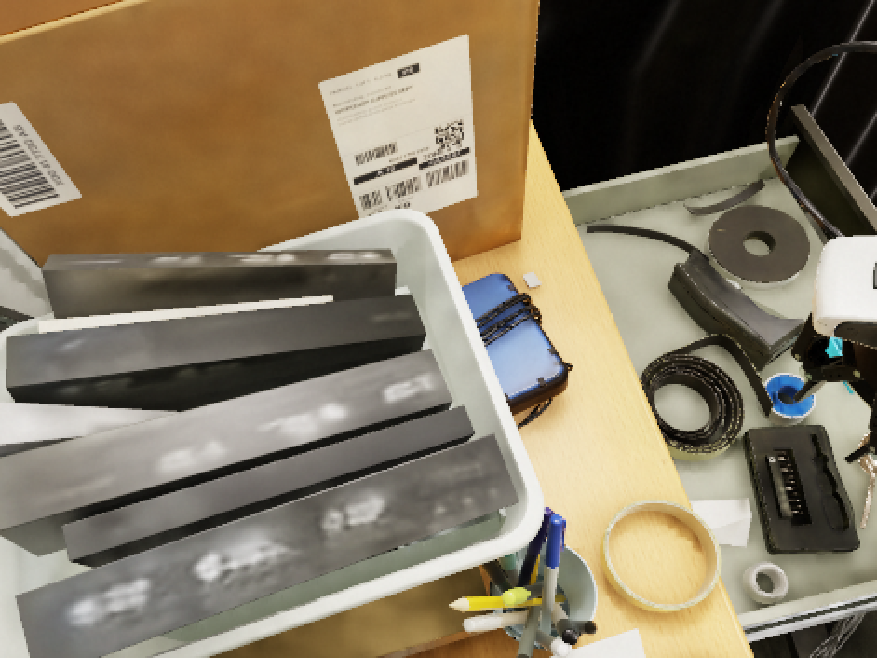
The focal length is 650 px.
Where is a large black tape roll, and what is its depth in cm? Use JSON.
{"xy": [773, 273], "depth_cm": 76.1}
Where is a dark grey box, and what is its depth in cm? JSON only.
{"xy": [377, 506], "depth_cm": 36.6}
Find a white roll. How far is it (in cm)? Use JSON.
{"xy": [747, 582], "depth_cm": 61.9}
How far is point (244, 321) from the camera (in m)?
0.41
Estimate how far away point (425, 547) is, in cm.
42.7
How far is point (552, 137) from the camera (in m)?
1.28
